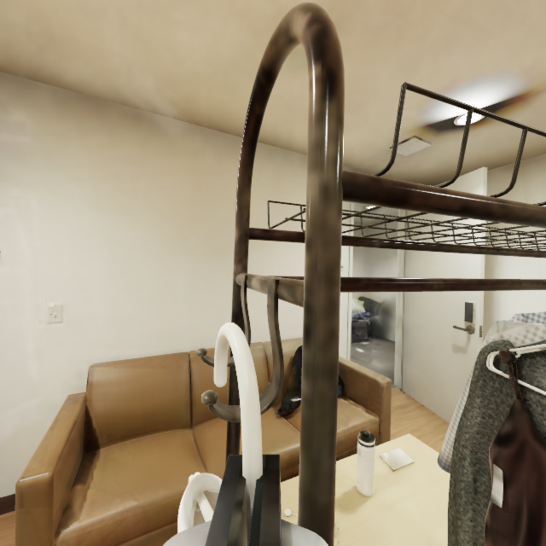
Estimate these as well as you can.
Prompt: I want to know how far the clothes rack @ [320, 159] is from the camera.
Response: I'd say 12.5 cm.

Prompt: Need depth of the white water bottle @ [365, 450] from the camera.
Response: Around 110.5 cm.

Prompt: Looking at this photo, what's the depth of pixel [240, 352]?
Response: The depth is 8.6 cm.

